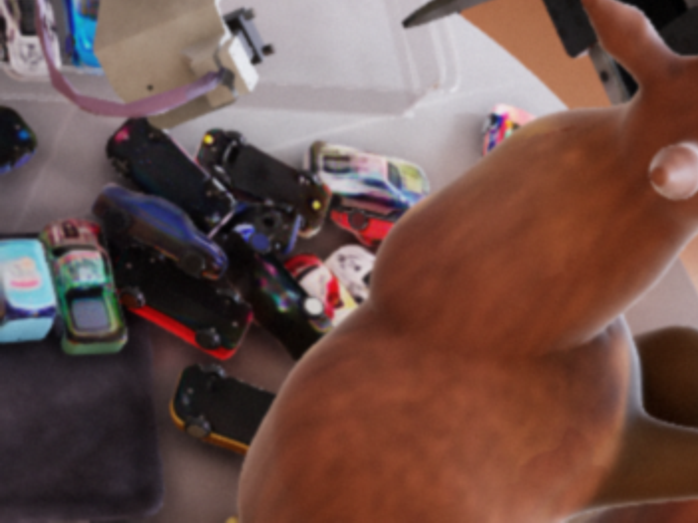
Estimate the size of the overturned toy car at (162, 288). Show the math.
Physical span ≈ 6.8 cm
Endpoints: (115, 263), (244, 334)
Span in the image = √((244 − 115)² + (334 − 263)²) = 147 px
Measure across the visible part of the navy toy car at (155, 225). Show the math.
Physical span ≈ 6.8 cm
Endpoints: (99, 193), (226, 265)
Span in the image = √((226 − 99)² + (265 − 193)²) = 146 px
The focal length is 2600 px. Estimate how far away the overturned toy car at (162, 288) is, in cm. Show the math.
Depth = focal length × physical span ÷ span in the image = 2600 × 6.8 ÷ 147 = 120.3 cm
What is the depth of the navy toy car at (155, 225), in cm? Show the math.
Depth = focal length × physical span ÷ span in the image = 2600 × 6.8 ÷ 146 = 121.1 cm
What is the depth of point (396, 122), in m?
1.34
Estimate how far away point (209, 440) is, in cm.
117.7
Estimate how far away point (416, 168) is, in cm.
130.9
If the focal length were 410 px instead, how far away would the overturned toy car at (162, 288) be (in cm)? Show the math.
Depth = focal length × physical span ÷ span in the image = 410 × 6.8 ÷ 147 = 19.0 cm
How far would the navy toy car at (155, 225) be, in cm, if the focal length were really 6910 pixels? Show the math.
Depth = focal length × physical span ÷ span in the image = 6910 × 6.8 ÷ 146 = 321.8 cm
